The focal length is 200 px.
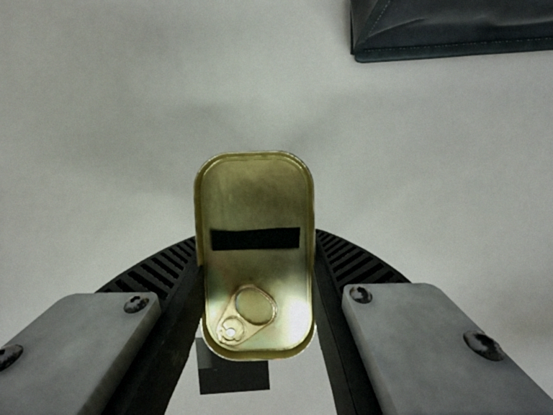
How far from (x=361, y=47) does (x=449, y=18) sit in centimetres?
6.3

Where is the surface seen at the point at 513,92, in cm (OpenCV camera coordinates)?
(21.5, -10.4, 18.0)

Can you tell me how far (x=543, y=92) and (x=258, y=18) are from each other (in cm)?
26.4

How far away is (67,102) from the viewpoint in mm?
178

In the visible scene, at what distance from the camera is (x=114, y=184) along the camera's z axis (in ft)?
0.60

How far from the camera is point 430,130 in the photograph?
18.2cm

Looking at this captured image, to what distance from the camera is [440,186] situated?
0.610 ft

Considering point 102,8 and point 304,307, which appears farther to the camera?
point 102,8

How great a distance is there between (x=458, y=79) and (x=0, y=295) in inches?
18.56

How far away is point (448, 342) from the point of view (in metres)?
0.05

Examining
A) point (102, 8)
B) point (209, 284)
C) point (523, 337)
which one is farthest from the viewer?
point (523, 337)

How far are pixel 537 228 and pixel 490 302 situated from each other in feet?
0.27

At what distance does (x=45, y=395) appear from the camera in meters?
0.04

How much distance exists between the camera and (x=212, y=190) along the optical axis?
94mm

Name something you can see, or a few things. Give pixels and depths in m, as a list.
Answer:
- tin can (230, 191): 0.094 m

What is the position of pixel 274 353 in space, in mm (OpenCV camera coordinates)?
(-1, 72, 98)

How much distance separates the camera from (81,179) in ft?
0.60
